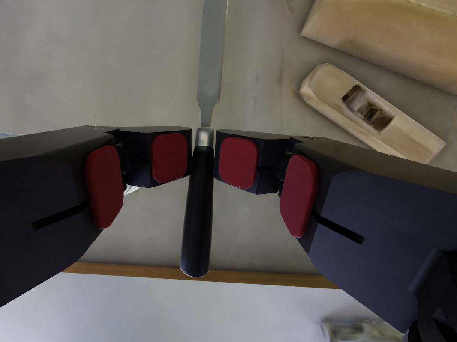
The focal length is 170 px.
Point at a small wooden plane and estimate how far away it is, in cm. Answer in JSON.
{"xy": [382, 138], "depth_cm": 18.3}
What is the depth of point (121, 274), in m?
0.229
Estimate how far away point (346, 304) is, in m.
0.206
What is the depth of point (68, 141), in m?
0.067
